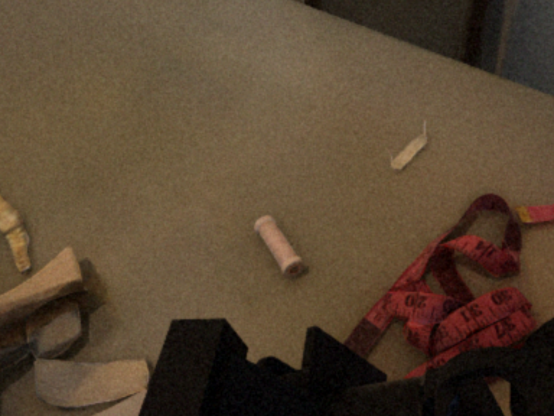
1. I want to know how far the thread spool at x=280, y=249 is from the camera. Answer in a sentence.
Looking through the camera, the thread spool at x=280, y=249 is about 37.5cm away.
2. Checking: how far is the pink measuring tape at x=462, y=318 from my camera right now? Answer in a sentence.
Looking through the camera, the pink measuring tape at x=462, y=318 is about 28.6cm away.
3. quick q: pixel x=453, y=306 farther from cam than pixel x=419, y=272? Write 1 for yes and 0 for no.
0
